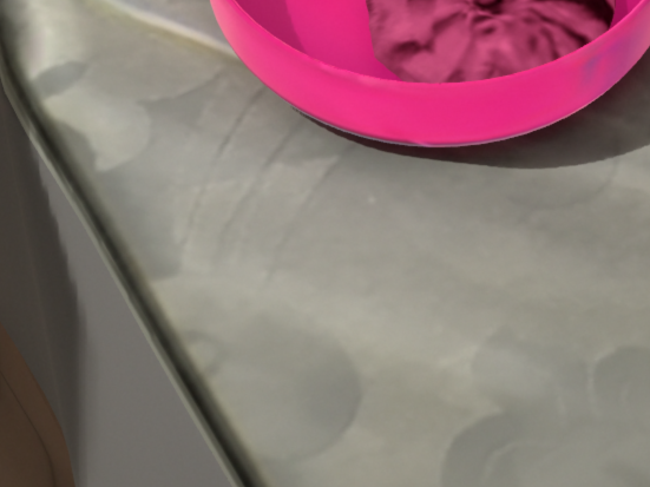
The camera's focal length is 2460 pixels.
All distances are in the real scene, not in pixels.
### Report the point-to-point distance between pixel 446,81 and pixel 293,105. Round it. Write numbers in words.
Three centimetres.

### Report the point-to-point distance between pixel 490,19 and pixel 632,64. Round it. Write numbers in words.
Three centimetres.

### Report the point-to-point distance between pixel 616,72 and pixel 520,43. Round it. Write numbers in words.
Two centimetres.

### I'd like the distance from the camera to pixel 616,72. Round it. Write numbers in words.
Forty-seven centimetres.

### From the viewpoint of this shot, is pixel 446,81 under 70 centimetres away? Write 1 for yes and 0 for no.
1

### distance camera pixel 520,43
Round it. Write numbers in words.
Forty-eight centimetres.

### I'd like the distance from the camera to pixel 293,105. Round it. Write numbers in words.
Forty-eight centimetres.

### What is the distance between the camera and pixel 632,64? Round it. Write numbers in words.
Forty-eight centimetres.

